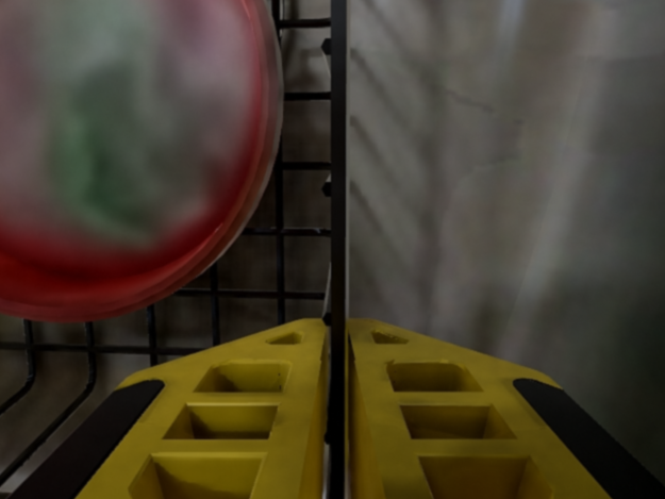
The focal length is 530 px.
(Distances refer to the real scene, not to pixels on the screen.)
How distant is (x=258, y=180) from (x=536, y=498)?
9.1 centimetres

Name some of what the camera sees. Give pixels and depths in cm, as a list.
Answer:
- black wire basket [335, 420]: 8.3 cm

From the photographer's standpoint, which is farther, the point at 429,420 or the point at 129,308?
the point at 129,308

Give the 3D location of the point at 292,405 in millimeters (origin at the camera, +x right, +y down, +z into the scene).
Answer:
(-5, 18, 62)

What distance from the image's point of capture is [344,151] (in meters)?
0.076

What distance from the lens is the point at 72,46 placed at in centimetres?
14.1

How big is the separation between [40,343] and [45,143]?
76 mm

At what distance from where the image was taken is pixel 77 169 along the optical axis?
147 millimetres

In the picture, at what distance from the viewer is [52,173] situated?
14.8cm

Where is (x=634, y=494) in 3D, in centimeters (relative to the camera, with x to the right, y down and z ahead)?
(2.6, 2.1, 4.6)

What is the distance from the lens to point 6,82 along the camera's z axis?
144 mm

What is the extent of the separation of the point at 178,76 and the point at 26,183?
0.176ft

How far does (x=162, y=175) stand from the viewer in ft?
0.477

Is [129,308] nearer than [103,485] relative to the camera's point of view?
No

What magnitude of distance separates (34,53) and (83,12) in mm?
18

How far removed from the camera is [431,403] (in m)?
0.062

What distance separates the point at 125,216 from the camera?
0.148 m

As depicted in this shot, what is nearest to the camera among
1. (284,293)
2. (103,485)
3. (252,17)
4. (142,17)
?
(103,485)
